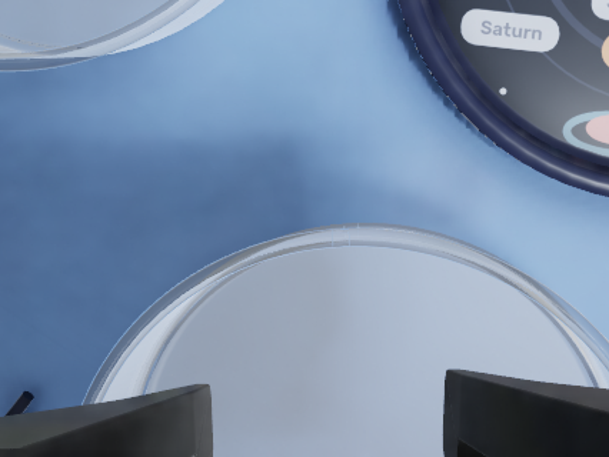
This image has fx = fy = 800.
| EE-frame delta to point <595, 46> (inches) | 2.3 to the right, then 2.4 up, then 2.1 forward |
| EE vertical move in image to aim at point <565, 197> | up |
| Fingers up or down in cam image for point <453, 110> | up |
| gripper lateral delta to point <565, 197> (inches) | 2.1 to the right |
| point <453, 110> side relative to gripper (left/right) | right |
